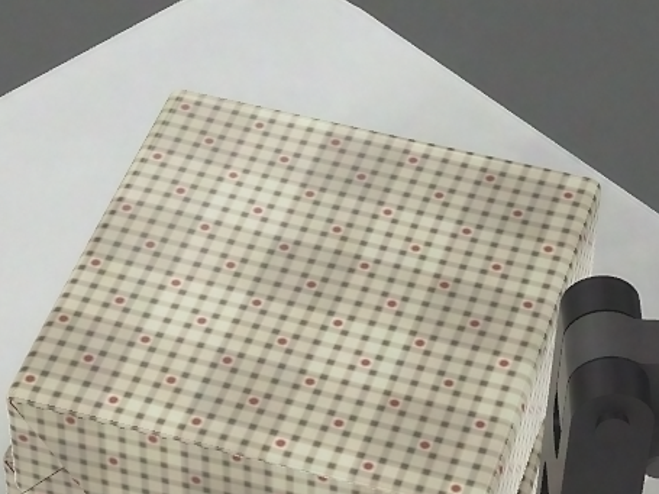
**Question:** At what distance from the camera does pixel <655, 147> appear in m? A rough figure will do. Just the number.
**Answer:** 1.90

**Question:** What's the depth of the beige plaid box at pixel <244, 247> in this frame in m? A rough figure will do. Just the number.
**Answer:** 0.57

**Question:** What is the distance between the camera and pixel <633, 49> in m? A rough figure will do. Just the number.
**Answer:** 1.98

